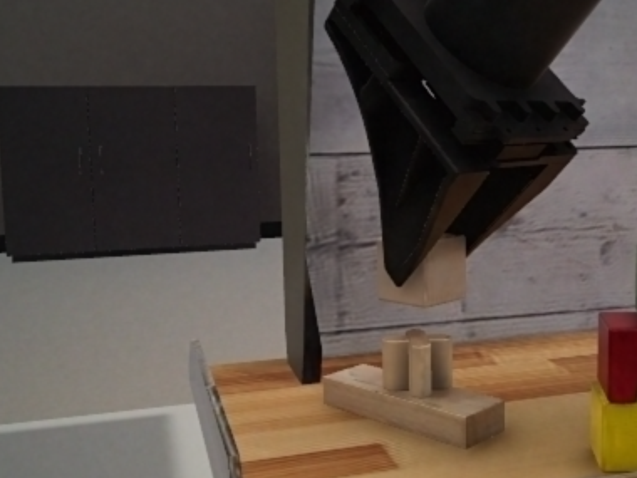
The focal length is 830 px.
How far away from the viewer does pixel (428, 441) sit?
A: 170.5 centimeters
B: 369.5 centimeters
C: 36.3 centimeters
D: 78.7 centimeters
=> C
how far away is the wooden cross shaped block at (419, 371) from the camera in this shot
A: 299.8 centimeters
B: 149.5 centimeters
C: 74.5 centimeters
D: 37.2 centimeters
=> D
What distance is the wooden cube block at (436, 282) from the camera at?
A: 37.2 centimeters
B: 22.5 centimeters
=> A
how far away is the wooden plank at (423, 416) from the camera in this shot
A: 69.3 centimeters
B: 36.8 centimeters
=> B
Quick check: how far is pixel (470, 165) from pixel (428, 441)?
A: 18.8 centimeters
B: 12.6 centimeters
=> B
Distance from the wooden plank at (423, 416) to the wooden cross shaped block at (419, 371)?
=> 2.0 centimeters
